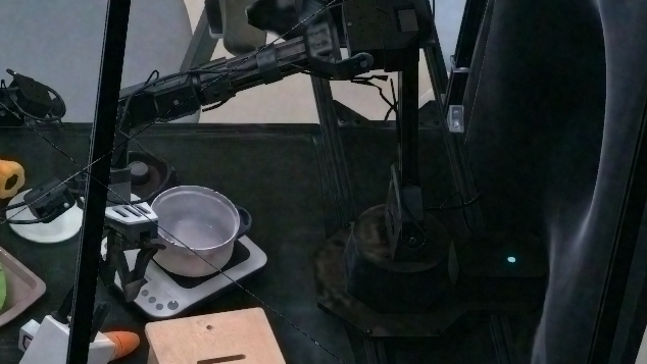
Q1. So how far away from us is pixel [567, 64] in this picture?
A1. About 369 centimetres.

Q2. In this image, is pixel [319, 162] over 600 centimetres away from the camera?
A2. No.

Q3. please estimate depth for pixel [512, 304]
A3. About 378 centimetres.

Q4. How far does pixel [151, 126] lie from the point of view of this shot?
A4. About 397 centimetres.

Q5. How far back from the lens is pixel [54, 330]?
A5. About 350 centimetres.

